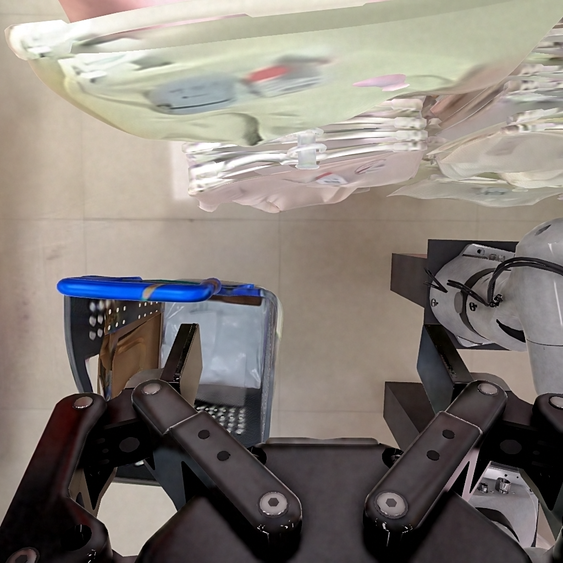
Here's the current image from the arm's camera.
1. Operator question: how far should I jog the arm left/right and up/down to center on the pale green garment located at (x=182, y=82)? Round it. Spell it out.
Left by seven centimetres, then up by nine centimetres
2. How far is the fingertip position from the surface at (x=360, y=86)? Round it. Spell it out.
Twenty-five centimetres
3. How far the fingers are from the surface at (x=231, y=72)? Round it. Spell it out.
Seventeen centimetres
4. Is the surface at (x=241, y=171) leftwards compared to the claw? Reply YES or NO.
YES
